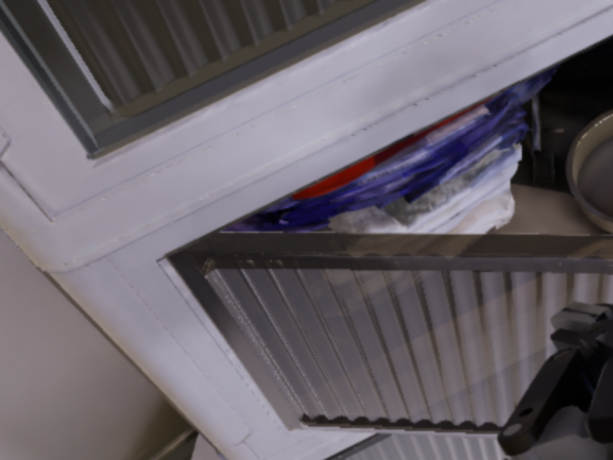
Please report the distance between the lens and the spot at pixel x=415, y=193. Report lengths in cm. 55.5 cm.
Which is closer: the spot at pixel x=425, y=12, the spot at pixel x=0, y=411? The spot at pixel x=425, y=12.
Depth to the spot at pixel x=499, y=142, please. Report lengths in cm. 54.9 cm.
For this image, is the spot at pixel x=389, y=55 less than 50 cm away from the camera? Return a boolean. True
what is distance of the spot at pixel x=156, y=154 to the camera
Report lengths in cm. 32.0 cm.
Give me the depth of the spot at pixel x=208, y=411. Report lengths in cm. 47.5 cm.
